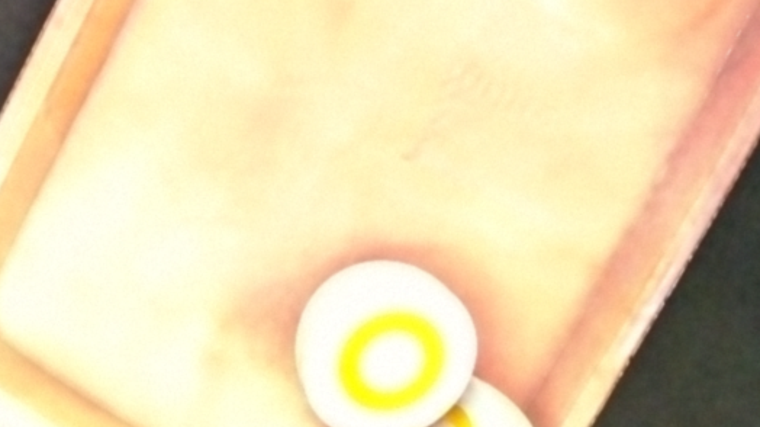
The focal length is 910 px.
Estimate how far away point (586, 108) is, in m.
0.219
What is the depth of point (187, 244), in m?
0.210
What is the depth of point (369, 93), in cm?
21.0
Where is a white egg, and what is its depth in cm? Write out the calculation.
Location: (372, 381)
Opposite edges: (317, 415), (446, 286)
Span in pixels = √((446 - 317)² + (415 - 286)²) = 182 px
Physical span ≈ 3.9 cm
Depth = focal length · physical span / span in pixels = 910 · 3.9 / 182 = 19.5 cm
